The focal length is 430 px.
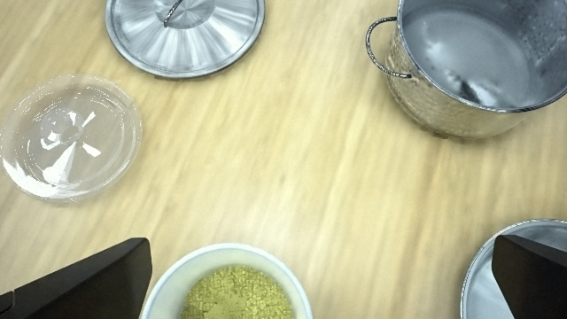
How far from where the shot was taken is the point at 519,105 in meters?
0.311

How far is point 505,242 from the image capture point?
0.101 meters

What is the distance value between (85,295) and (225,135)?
0.225 meters

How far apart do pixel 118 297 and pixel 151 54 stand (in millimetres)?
253

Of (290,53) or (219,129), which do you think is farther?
(290,53)

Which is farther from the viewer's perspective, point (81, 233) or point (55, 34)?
point (55, 34)

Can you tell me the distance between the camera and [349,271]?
270mm

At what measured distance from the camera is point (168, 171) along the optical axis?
288mm

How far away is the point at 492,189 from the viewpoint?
29.1 centimetres

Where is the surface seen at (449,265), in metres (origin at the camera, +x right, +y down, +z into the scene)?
(0.106, 0.068, 0.273)

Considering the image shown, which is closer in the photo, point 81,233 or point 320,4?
point 81,233

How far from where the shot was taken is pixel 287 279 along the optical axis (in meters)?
0.197

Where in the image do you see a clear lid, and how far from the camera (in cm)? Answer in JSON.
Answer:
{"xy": [72, 127], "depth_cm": 26.5}

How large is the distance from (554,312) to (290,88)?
24.7 cm

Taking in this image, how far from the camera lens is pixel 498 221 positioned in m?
0.283

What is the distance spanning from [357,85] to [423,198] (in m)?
0.094

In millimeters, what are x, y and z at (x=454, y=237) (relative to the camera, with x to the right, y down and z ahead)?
(112, 51, 279)

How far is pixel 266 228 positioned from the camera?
277mm
